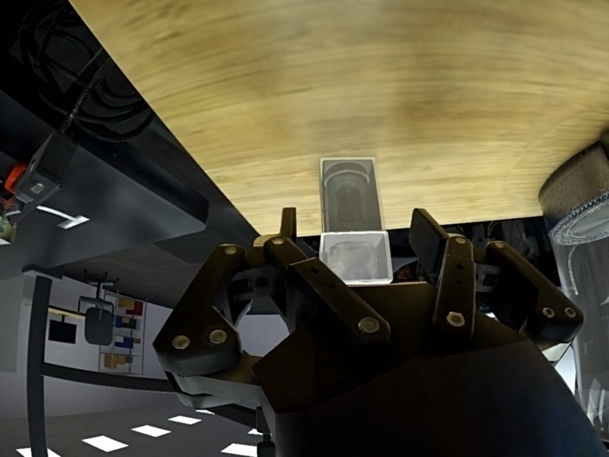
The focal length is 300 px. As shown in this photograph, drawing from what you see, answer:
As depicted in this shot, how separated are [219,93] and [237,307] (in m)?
0.099

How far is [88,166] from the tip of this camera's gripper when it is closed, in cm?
18.7

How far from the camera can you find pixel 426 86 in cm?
12.8

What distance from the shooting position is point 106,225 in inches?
10.57

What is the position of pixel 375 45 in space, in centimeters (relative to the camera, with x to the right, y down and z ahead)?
(2.9, -7.6, 10.8)

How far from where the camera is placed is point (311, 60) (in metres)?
0.117

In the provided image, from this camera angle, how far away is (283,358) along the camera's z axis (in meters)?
0.074

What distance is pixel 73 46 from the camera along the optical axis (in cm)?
73.4

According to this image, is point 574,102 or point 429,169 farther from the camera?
point 429,169

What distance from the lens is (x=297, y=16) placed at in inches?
3.78

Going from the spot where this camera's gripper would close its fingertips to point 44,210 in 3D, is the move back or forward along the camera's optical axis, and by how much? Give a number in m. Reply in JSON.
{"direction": "forward", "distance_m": 0.055}

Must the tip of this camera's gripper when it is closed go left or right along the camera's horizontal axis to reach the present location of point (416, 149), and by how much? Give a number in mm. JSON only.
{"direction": "right", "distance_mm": 41}

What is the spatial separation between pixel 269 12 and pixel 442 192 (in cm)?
19.0

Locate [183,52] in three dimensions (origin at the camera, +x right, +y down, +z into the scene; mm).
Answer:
(-51, -75, 107)

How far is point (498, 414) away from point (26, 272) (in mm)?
696

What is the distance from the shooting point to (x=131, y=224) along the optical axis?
0.268m

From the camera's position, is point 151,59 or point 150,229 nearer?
point 151,59

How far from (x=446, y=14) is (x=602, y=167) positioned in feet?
0.556

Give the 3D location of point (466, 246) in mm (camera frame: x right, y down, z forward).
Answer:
(69, 7, 117)

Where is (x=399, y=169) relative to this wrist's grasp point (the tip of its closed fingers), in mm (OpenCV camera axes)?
(36, -35, 26)

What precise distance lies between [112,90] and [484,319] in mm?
1359

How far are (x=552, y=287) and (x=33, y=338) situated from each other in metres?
0.707

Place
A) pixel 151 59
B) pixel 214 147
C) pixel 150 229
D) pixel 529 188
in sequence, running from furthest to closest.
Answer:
pixel 150 229
pixel 529 188
pixel 214 147
pixel 151 59

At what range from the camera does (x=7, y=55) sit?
0.317 ft

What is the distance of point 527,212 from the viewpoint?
0.262 m

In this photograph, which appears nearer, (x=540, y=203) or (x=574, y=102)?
(x=574, y=102)

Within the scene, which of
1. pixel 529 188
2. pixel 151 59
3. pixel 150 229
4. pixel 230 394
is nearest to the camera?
pixel 230 394
